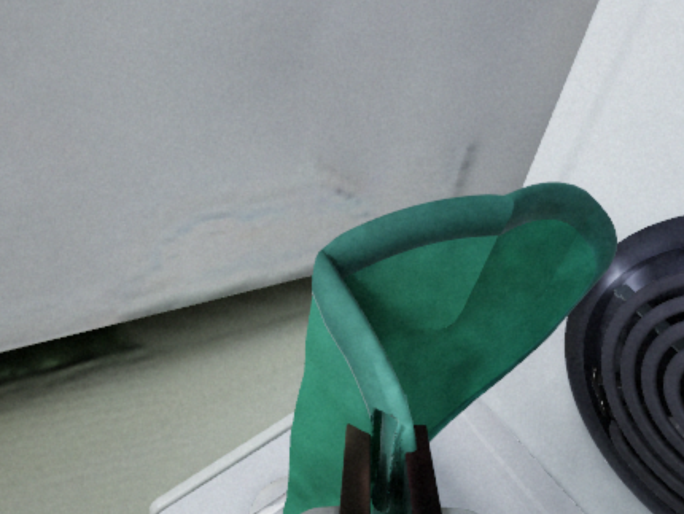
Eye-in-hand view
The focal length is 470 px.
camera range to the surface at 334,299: 11.2 centimeters
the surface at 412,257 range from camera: 12.3 centimeters
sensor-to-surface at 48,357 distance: 54.5 centimeters
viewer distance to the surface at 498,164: 63.1 centimeters
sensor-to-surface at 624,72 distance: 23.6 centimeters
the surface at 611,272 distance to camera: 26.1 centimeters
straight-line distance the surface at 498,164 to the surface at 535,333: 45.7 centimeters
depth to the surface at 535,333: 22.1 centimeters
